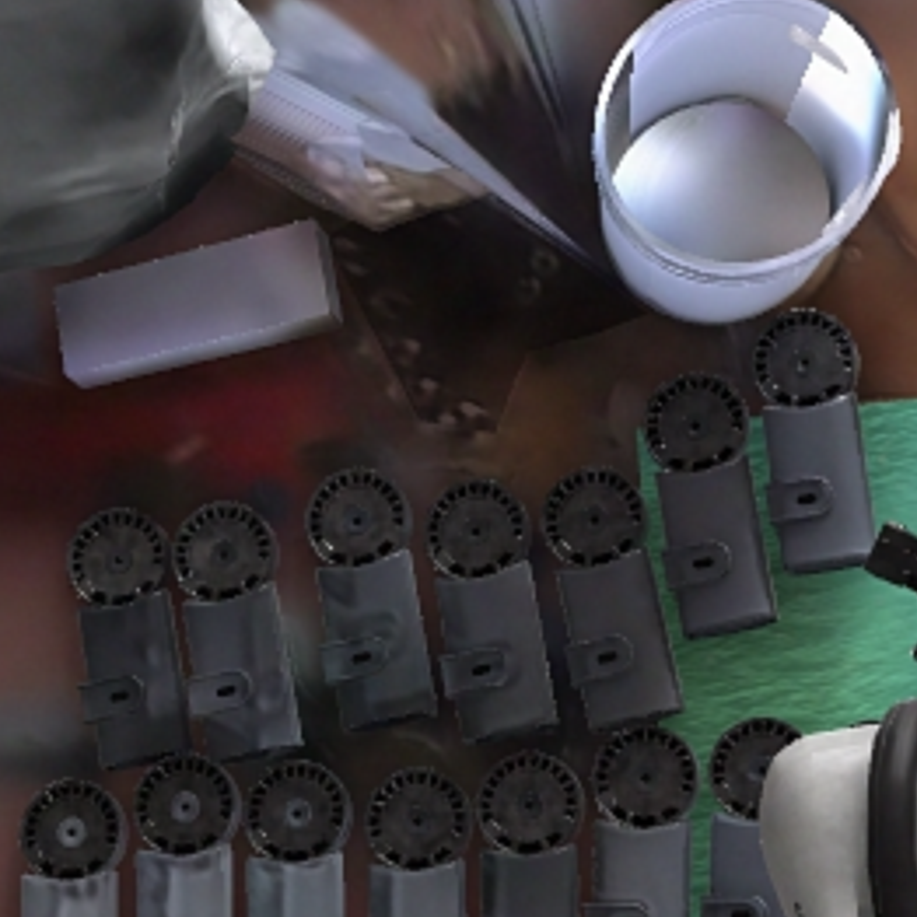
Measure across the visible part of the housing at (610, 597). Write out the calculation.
Real size ~ 16.9 cm
Opposite edges: (585, 465), (634, 724)
Size in the image = sqrt((634 - 585)**2 + (724 - 465)**2) = 264 px
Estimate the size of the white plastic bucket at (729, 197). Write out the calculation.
Real size ~ 17.4 cm
Opposite edges: (622, 49), (839, 238)
Size in the image = sqrt((839 - 622)**2 + (238 - 49)**2) = 288 px
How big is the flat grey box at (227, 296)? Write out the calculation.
Real size ~ 17.8 cm
Opposite edges: (59, 336), (332, 272)
Size in the image = sqrt((332 - 59)**2 + (336 - 272)**2) = 280 px
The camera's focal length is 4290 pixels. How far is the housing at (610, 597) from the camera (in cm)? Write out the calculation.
Distance from the camera = focal length * real size / size in the image = 4290 * 16.9 / 264 = 274.6 cm
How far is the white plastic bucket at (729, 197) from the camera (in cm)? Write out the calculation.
Distance from the camera = focal length * real size / size in the image = 4290 * 17.4 / 288 = 259.2 cm
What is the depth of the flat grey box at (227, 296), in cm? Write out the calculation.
Distance from the camera = focal length * real size / size in the image = 4290 * 17.8 / 280 = 272.7 cm
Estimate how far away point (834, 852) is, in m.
1.934
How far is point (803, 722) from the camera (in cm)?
258.1
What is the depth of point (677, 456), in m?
2.609
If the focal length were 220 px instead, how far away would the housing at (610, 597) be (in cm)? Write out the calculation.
Distance from the camera = focal length * real size / size in the image = 220 * 16.9 / 264 = 14.1 cm
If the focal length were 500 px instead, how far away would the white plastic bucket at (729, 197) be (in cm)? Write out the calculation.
Distance from the camera = focal length * real size / size in the image = 500 * 17.4 / 288 = 30.2 cm
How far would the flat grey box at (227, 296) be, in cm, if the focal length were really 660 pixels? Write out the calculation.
Distance from the camera = focal length * real size / size in the image = 660 * 17.8 / 280 = 42.0 cm
